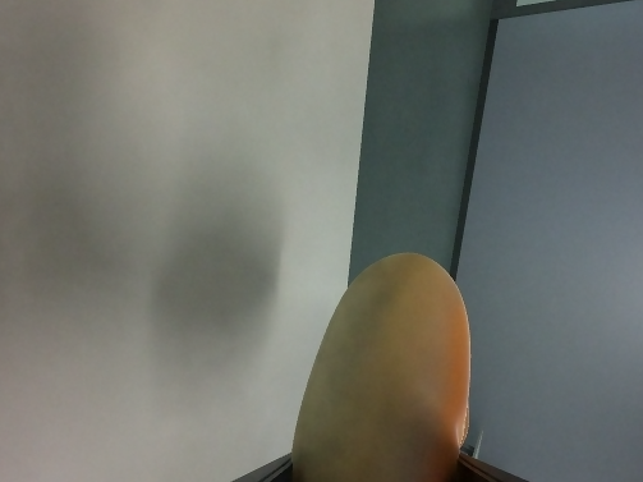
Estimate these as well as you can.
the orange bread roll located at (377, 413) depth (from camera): 6.1 centimetres.
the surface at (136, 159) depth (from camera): 15.1 centimetres.
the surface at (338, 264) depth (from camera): 29.1 centimetres.
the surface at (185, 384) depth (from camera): 18.7 centimetres.
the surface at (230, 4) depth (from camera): 17.3 centimetres.
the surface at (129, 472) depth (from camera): 17.0 centimetres.
